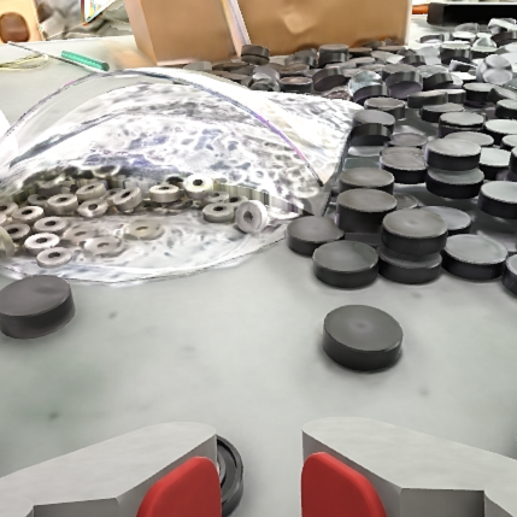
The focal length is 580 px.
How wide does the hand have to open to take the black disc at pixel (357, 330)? 1.3 inches
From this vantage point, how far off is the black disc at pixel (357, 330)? 9.6 inches
